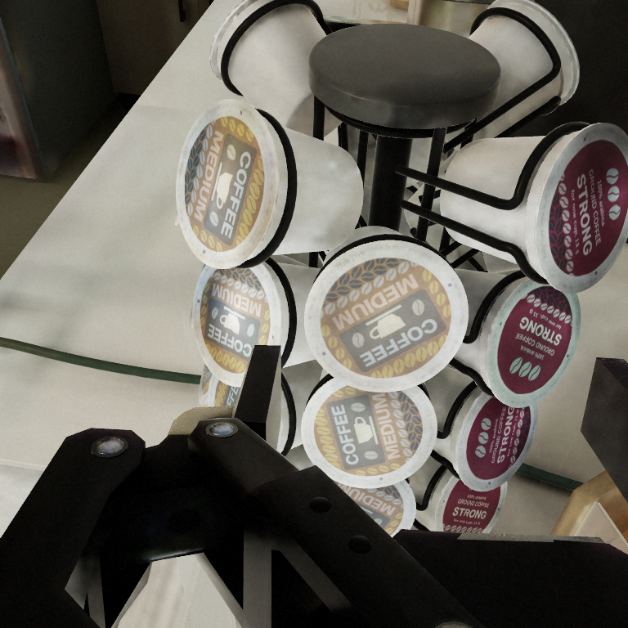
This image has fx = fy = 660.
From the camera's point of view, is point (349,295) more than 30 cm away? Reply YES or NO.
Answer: NO
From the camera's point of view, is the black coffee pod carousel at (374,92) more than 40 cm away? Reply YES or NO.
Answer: NO
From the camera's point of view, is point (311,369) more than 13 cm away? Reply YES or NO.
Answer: YES
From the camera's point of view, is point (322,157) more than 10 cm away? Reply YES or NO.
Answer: YES
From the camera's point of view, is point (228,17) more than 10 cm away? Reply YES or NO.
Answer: YES
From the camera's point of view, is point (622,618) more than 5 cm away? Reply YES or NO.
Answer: YES
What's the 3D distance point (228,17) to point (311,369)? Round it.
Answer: 15 cm
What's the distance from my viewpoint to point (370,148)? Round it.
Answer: 28 cm
